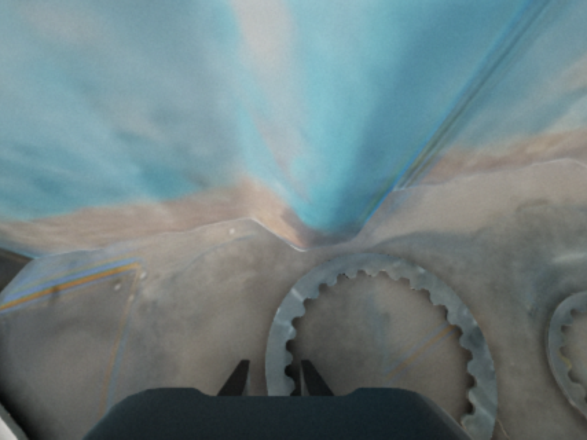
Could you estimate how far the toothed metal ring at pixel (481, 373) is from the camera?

around 0.153m

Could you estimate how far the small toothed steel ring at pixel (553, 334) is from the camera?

around 0.163m

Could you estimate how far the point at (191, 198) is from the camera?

around 0.141m

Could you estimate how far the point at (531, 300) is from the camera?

around 0.172m

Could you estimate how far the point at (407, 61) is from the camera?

around 0.060m

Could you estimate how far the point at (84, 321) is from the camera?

around 0.152m

